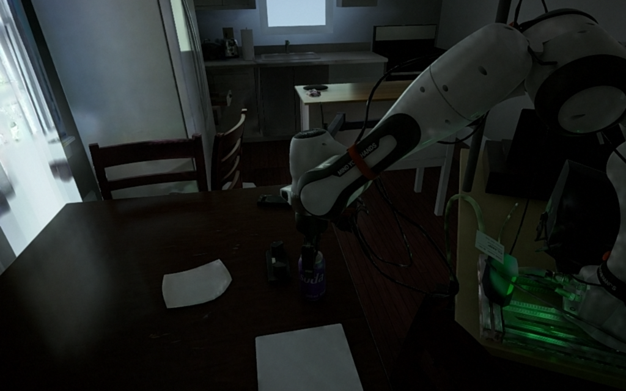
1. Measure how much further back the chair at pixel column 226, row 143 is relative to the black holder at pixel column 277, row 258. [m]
0.52 metres.
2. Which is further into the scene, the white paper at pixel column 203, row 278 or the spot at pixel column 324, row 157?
The white paper at pixel column 203, row 278.
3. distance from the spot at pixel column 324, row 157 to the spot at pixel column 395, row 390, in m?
0.49 metres.
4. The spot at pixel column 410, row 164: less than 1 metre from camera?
Nope.
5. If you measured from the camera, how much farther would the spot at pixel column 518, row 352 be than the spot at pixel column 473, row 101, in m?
0.26 metres.
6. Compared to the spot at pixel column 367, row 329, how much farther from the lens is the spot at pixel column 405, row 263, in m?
1.39 metres.
